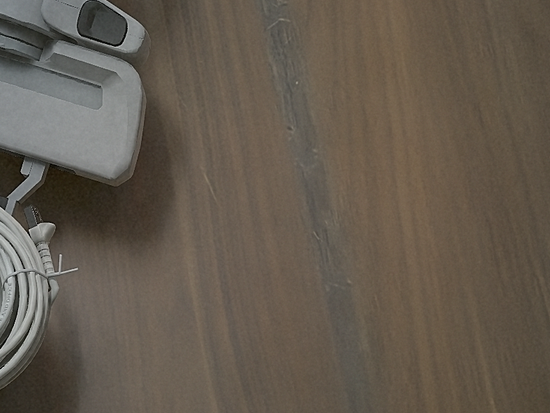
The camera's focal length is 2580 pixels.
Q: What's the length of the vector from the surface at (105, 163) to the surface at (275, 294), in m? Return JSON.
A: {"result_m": 0.14}
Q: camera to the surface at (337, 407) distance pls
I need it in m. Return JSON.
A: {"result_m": 1.61}
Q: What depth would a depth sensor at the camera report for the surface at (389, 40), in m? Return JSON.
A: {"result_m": 1.74}
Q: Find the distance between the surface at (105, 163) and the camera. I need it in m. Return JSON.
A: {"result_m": 1.60}
